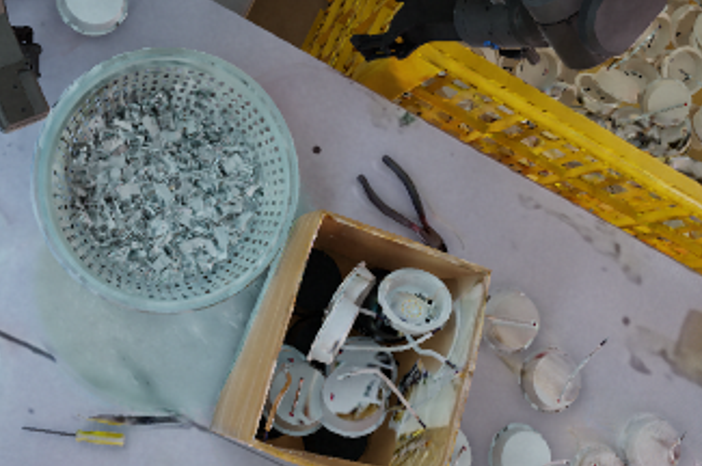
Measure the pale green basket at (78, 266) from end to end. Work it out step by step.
Actual size ≈ 25.5 cm
Edges: (30, 181), (298, 181)
Size in the image = 298 - 30 = 268 px
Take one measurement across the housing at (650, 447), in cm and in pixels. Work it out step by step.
Actual size ≈ 6.7 cm
Edges: (624, 431), (677, 463)
Size in the image = √((677 - 624)² + (463 - 431)²) = 62 px
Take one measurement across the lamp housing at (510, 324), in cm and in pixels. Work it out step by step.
Actual size ≈ 7.1 cm
Edges: (507, 353), (515, 289)
Size in the image = √((515 - 507)² + (353 - 289)²) = 64 px
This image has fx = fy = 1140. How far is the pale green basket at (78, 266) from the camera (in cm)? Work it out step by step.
Distance from the camera = focal length × actual size / size in the image = 1140 × 25.5 / 268 = 108.5 cm
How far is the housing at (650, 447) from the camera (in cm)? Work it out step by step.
Distance from the camera = focal length × actual size / size in the image = 1140 × 6.7 / 62 = 123.2 cm
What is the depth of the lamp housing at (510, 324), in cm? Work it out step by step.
Distance from the camera = focal length × actual size / size in the image = 1140 × 7.1 / 64 = 126.5 cm
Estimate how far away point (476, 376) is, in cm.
125.5
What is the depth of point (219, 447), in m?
1.15
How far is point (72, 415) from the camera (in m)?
1.11
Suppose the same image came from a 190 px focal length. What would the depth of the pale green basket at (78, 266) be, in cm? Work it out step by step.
Distance from the camera = focal length × actual size / size in the image = 190 × 25.5 / 268 = 18.1 cm
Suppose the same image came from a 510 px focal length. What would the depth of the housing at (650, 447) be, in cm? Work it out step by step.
Distance from the camera = focal length × actual size / size in the image = 510 × 6.7 / 62 = 55.1 cm
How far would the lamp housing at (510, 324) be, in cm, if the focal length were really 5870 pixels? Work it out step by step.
Distance from the camera = focal length × actual size / size in the image = 5870 × 7.1 / 64 = 651.2 cm
